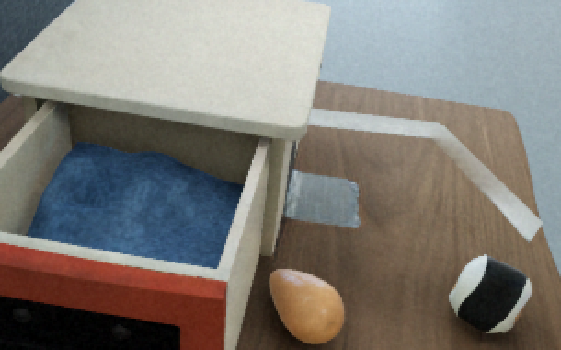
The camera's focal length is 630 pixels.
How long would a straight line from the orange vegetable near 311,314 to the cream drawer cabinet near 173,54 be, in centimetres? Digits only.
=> 15.7
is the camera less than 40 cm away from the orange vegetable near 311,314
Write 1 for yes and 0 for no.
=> 1
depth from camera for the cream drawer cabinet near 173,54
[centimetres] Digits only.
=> 34.9
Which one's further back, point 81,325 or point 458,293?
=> point 458,293
